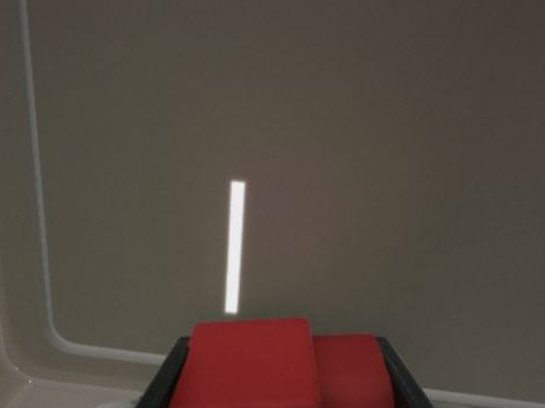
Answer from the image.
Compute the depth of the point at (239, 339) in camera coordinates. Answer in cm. Approximately 9.1 centimeters
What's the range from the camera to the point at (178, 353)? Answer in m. Approximately 0.087 meters
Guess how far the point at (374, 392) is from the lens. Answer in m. Approximately 0.075 meters
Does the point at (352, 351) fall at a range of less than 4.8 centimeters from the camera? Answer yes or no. No
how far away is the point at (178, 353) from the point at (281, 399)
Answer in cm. Approximately 3.4 centimeters
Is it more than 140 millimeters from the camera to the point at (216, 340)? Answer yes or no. No
